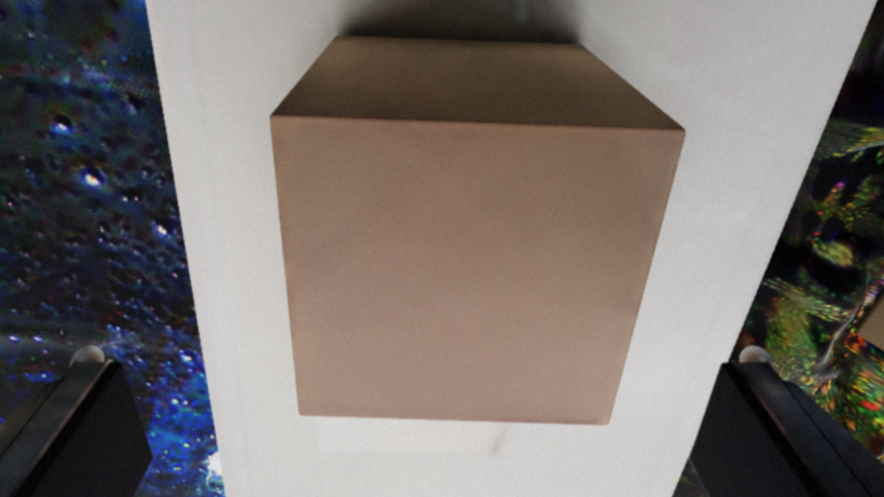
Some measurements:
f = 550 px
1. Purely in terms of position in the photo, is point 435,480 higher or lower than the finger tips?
Lower
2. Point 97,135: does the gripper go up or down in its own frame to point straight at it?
Down
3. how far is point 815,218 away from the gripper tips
371 mm
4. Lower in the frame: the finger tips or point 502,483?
Point 502,483
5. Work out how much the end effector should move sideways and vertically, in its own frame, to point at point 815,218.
257 mm right, then 109 mm down
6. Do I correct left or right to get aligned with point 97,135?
Left
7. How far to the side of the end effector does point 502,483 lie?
29 mm right
